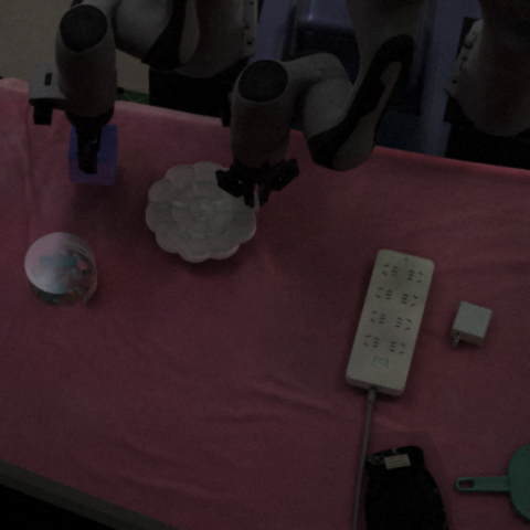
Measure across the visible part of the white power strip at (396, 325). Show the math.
True size ≈ 8.9 cm
Edges: (361, 316), (418, 331)
Size in pixels = sqrt((418 - 361)^2 + (331 - 316)^2) = 59 px
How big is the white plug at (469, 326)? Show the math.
True size ≈ 5.6 cm
Edges: (465, 340), (477, 305)
Size in pixels = sqrt((477 - 465)^2 + (340 - 305)^2) = 37 px
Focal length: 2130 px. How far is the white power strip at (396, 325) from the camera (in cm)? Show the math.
Depth = focal length * true size / size in pixels = 2130 * 8.9 / 59 = 321.3 cm
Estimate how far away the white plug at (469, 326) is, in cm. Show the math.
Depth = focal length * true size / size in pixels = 2130 * 5.6 / 37 = 322.4 cm
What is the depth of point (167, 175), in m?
3.340
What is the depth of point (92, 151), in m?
3.197
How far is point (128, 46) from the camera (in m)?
3.083
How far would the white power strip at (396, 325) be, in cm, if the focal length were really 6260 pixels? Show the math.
Depth = focal length * true size / size in pixels = 6260 * 8.9 / 59 = 944.3 cm
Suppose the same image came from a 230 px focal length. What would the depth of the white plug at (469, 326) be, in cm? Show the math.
Depth = focal length * true size / size in pixels = 230 * 5.6 / 37 = 34.8 cm
